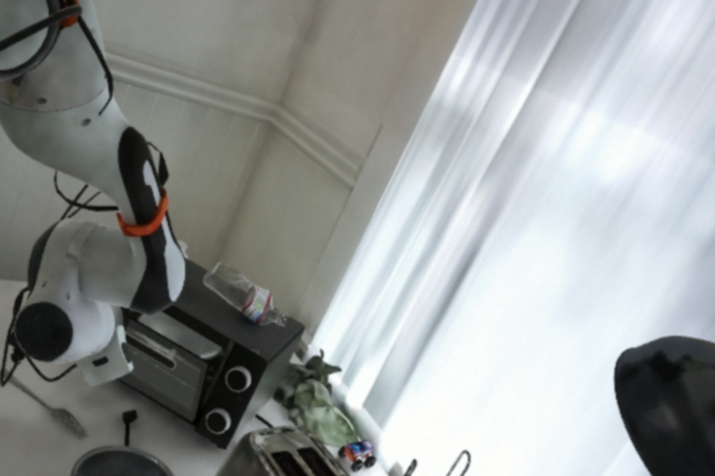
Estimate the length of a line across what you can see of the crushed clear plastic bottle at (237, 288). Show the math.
Real size ≈ 17.4 cm
Edges: (211, 268), (285, 324)
Size in pixels = √((285 - 211)² + (324 - 268)²) = 93 px
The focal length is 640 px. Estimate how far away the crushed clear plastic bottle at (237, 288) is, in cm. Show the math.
Distance from the camera = focal length · real size / size in pixels = 640 · 17.4 / 93 = 119.7 cm
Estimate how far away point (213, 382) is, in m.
1.142
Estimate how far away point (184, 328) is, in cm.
130.3
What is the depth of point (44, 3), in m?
0.458
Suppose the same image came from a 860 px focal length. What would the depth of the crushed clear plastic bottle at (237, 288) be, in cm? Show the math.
Distance from the camera = focal length · real size / size in pixels = 860 · 17.4 / 93 = 160.9 cm
